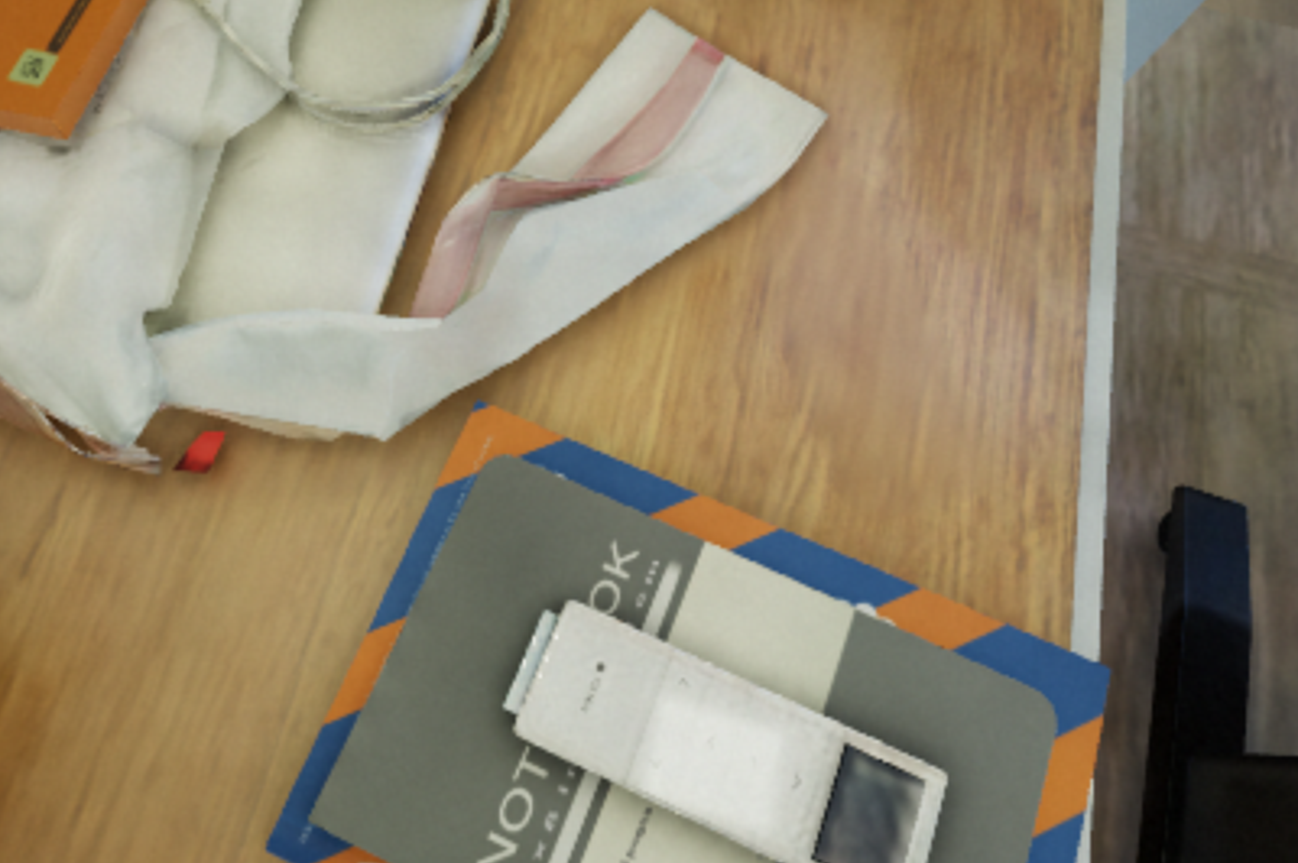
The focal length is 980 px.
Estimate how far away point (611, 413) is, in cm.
39.5
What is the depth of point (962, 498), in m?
0.387
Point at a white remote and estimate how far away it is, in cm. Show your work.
Position in the image: (725, 751)
Edge pixels: (522, 661), (931, 849)
Span in the image = √((931 − 522)² + (849 − 661)²) = 450 px
Physical span ≈ 13.5 cm
Depth = focal length × physical span / span in the image = 980 × 13.5 / 450 = 29.4 cm
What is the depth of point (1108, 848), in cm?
100.4
